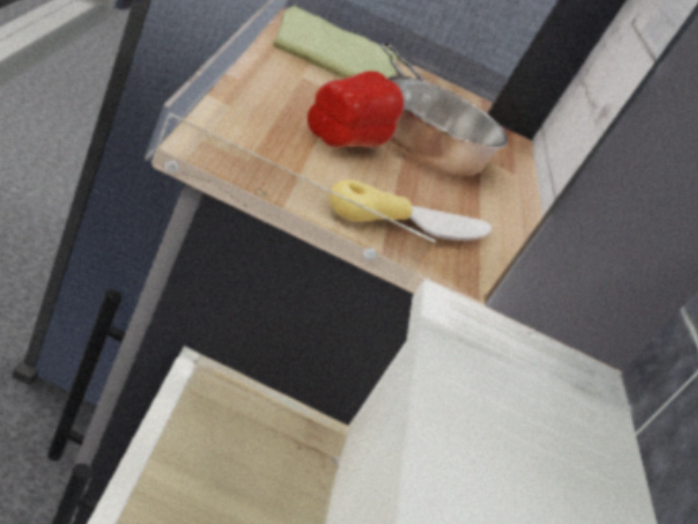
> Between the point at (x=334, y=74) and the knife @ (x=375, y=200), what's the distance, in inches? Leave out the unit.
10
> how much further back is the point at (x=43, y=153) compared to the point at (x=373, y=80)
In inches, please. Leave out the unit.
40
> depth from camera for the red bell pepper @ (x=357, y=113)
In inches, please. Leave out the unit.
22
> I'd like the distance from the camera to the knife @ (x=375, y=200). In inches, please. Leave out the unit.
19
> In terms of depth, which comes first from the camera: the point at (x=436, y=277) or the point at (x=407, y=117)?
point at (x=436, y=277)
